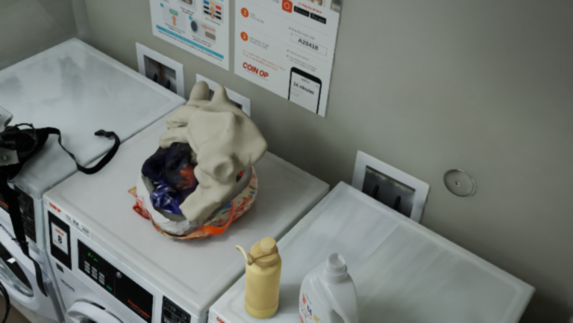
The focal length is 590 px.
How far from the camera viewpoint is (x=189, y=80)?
95.17 inches

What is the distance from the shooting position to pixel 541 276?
188.4 cm

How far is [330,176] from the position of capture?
7.295 feet

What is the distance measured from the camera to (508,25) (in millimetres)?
1509

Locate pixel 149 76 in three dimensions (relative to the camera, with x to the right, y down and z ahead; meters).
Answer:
(-0.601, -0.372, 2.569)

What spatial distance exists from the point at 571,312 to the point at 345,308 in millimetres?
945

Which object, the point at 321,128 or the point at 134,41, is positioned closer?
the point at 321,128

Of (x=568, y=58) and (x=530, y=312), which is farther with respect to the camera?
(x=530, y=312)

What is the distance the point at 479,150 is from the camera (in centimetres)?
176.6

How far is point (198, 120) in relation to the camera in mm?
1641

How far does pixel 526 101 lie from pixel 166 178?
1.039m

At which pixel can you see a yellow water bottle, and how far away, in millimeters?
[257,266], 1464 millimeters

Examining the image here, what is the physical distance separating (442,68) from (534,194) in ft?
1.529

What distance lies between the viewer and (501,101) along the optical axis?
64.37 inches

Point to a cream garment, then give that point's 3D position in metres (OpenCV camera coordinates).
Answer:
(211, 138), at (-0.207, -0.063, 1.612)

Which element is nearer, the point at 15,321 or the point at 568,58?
the point at 568,58

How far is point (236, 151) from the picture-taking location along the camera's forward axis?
161.4 centimetres

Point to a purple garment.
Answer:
(166, 195)

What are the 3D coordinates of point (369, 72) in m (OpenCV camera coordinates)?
(0.263, -0.282, 1.851)

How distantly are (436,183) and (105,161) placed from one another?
3.652 feet
